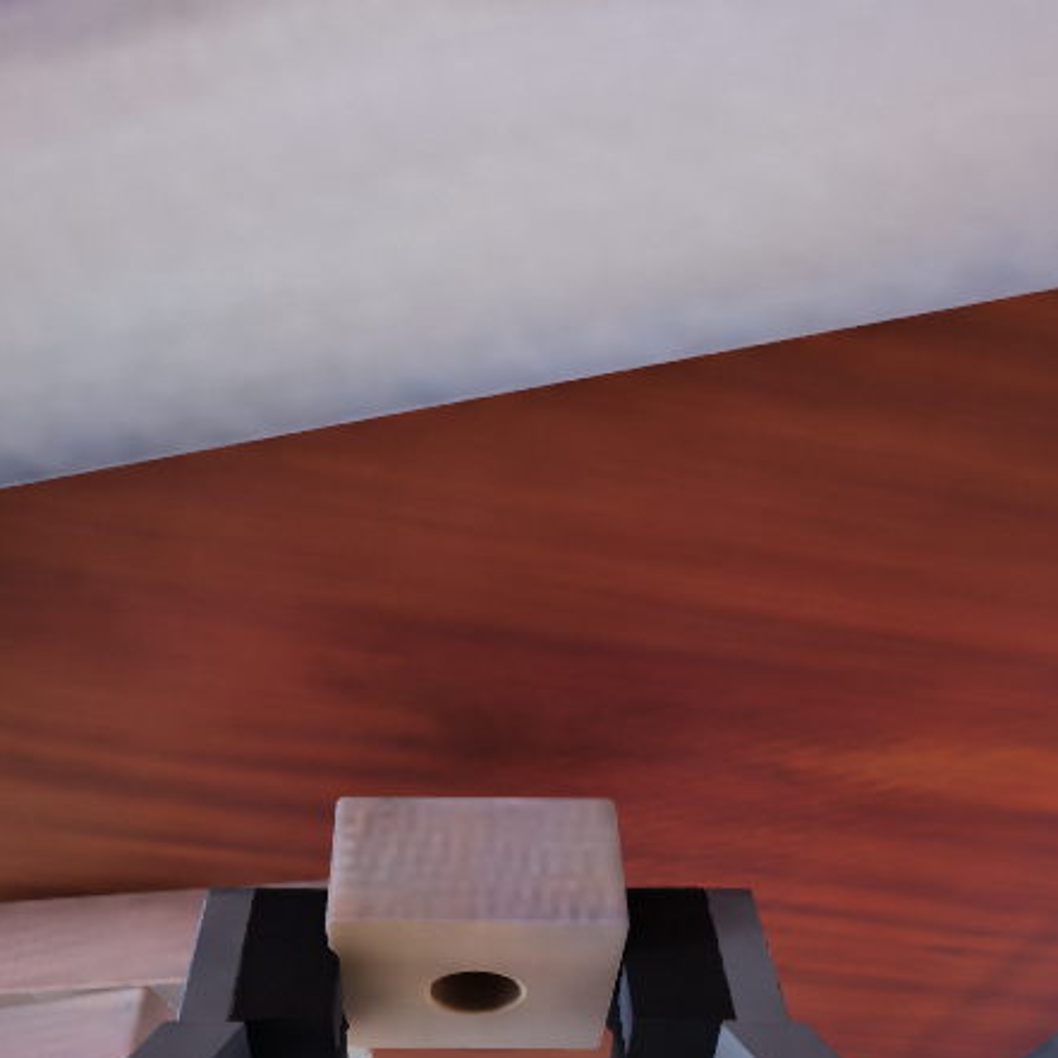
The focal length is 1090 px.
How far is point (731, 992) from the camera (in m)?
0.10
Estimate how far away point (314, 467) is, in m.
0.11
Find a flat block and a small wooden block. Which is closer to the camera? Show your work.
Flat block: pixel (44, 965), depth ≈ 15.5 cm
Small wooden block: pixel (448, 929), depth ≈ 10.4 cm
Depths: 10.4 < 15.5
Answer: small wooden block
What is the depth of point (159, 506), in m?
0.11
